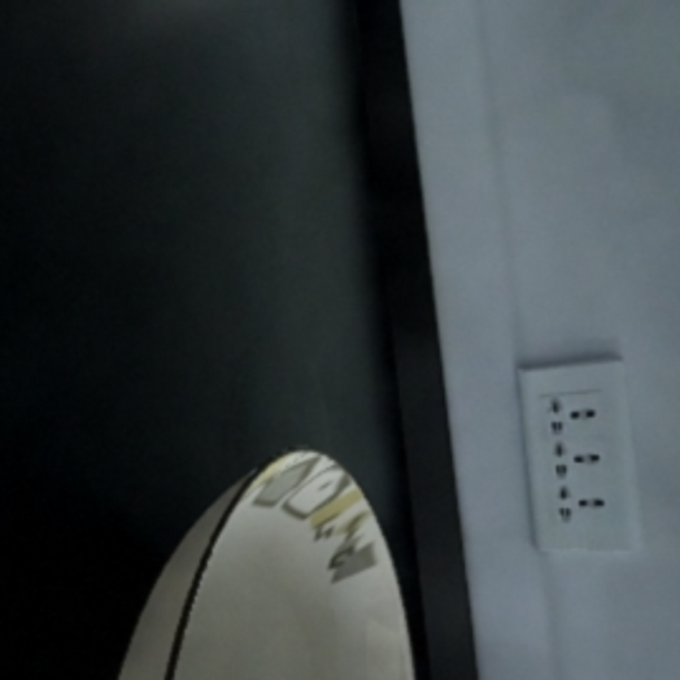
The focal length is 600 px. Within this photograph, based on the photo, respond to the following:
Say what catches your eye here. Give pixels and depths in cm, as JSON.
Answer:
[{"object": "white wall socket", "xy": [592, 395], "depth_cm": 56.8}]

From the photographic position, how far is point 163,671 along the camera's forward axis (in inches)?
4.34

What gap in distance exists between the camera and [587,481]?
1.838ft

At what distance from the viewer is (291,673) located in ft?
0.751

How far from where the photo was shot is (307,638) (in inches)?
9.70

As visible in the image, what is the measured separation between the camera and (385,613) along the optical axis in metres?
0.270

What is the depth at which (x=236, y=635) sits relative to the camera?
195mm

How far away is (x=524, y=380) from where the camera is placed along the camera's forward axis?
583 mm
